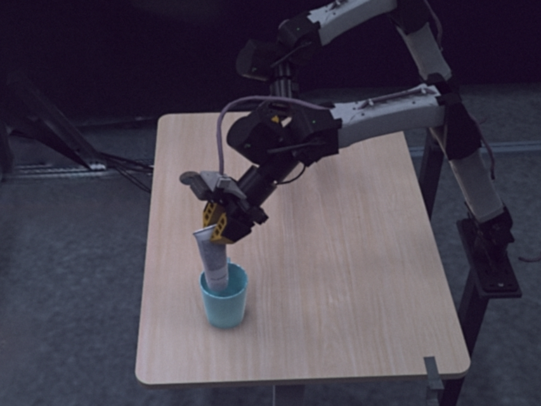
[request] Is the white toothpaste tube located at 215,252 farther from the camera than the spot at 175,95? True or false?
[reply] False.
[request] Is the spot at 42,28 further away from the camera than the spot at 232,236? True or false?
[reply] True.
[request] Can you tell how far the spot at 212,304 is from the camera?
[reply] Depth: 1.38 m.
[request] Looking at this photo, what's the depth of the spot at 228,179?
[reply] Roughly 1.20 m from the viewpoint.
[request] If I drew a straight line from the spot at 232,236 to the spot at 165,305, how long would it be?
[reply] The distance is about 0.28 m.
